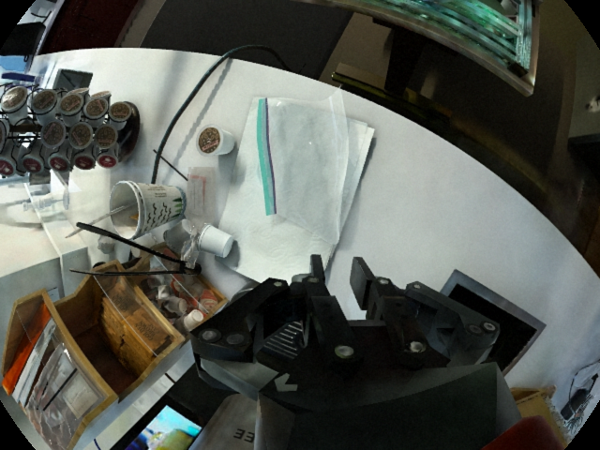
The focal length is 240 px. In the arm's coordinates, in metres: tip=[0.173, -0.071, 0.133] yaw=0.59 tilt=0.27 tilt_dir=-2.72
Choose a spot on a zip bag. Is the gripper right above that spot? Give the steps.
Zip bag: pixel (314, 140)
Spot straight below the gripper: (348, 225)
Gap right in the picture ~ -0.057 m
Gap up in the picture ~ 0.115 m
Picture right, in the arm's axes = (cos(yaw), sin(yaw)) = (cos(0.59), sin(0.59)) = (0.831, 0.556)
Picture up, in the arm's axes = (-sin(yaw), cos(yaw)) = (-0.556, 0.831)
Move = gap right * picture right + gap up * picture up = -0.057 * (0.831, 0.556) + 0.115 * (-0.556, 0.831) = (-0.111, 0.064) m
Goal = tip + move = (0.173, -0.071) + (-0.111, 0.064) = (0.062, -0.007) m
Length of the move = sqrt((-0.111)**2 + 0.064**2) = 0.128 m
Lined up (within 0.02 m)? 0.128 >= 0.02, so no
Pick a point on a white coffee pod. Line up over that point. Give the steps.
White coffee pod: pixel (219, 139)
Spot straight below the gripper: (348, 225)
Gap right in the picture ~ -0.183 m
Gap up in the picture ~ 0.111 m
Picture right, in the arm's axes = (cos(yaw), sin(yaw)) = (cos(0.59), sin(0.59)) = (0.831, 0.556)
Picture up, in the arm's axes = (-sin(yaw), cos(yaw)) = (-0.556, 0.831)
Move = gap right * picture right + gap up * picture up = -0.183 * (0.831, 0.556) + 0.111 * (-0.556, 0.831) = (-0.214, -0.010) m
Goal = tip + move = (0.173, -0.071) + (-0.214, -0.010) = (-0.041, -0.081) m
Length of the move = sqrt((-0.214)**2 + (-0.010)**2) = 0.214 m
Lined up before moving (within 0.02 m)? 0.214 >= 0.02, so no
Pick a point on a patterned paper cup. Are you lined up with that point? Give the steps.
Patterned paper cup: pixel (160, 199)
Spot straight below the gripper: (348, 225)
Gap right in the picture ~ -0.274 m
Gap up in the picture ~ 0.022 m
Picture right, in the arm's axes = (cos(yaw), sin(yaw)) = (cos(0.59), sin(0.59)) = (0.831, 0.556)
Picture up, in the arm's axes = (-sin(yaw), cos(yaw)) = (-0.556, 0.831)
Move = gap right * picture right + gap up * picture up = -0.274 * (0.831, 0.556) + 0.022 * (-0.556, 0.831) = (-0.240, -0.134) m
Goal = tip + move = (0.173, -0.071) + (-0.240, -0.134) = (-0.067, -0.205) m
Length of the move = sqrt((-0.240)**2 + (-0.134)**2) = 0.275 m
Lined up (within 0.02 m)? 0.275 >= 0.02, so no
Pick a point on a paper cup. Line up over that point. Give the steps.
Paper cup: pixel (129, 191)
Spot straight below the gripper: (348, 225)
Gap right in the picture ~ -0.337 m
Gap up in the picture ~ 0.033 m
Picture right, in the arm's axes = (cos(yaw), sin(yaw)) = (cos(0.59), sin(0.59)) = (0.831, 0.556)
Picture up, in the arm's axes = (-sin(yaw), cos(yaw)) = (-0.556, 0.831)
Move = gap right * picture right + gap up * picture up = -0.337 * (0.831, 0.556) + 0.033 * (-0.556, 0.831) = (-0.298, -0.160) m
Goal = tip + move = (0.173, -0.071) + (-0.298, -0.160) = (-0.125, -0.231) m
Length of the move = sqrt((-0.298)**2 + (-0.160)**2) = 0.338 m
Lined up before moving (within 0.02 m)? 0.338 >= 0.02, so no
